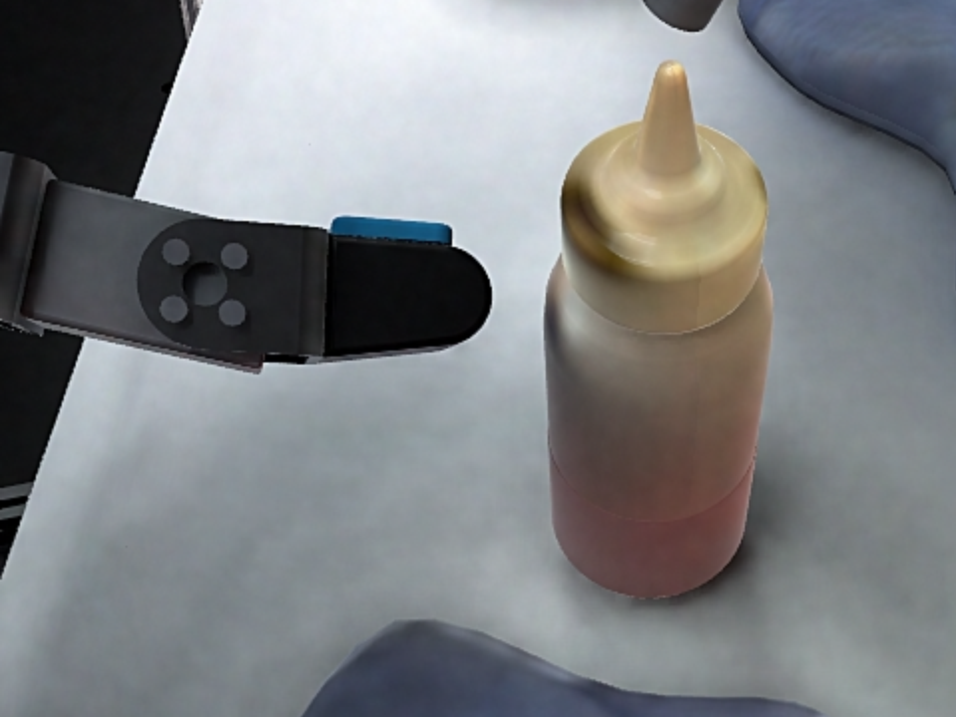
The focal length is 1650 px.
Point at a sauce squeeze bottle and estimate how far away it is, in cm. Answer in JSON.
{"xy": [658, 463], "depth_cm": 30.3}
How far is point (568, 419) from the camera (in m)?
0.304
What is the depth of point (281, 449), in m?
0.373
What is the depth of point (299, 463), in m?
0.371
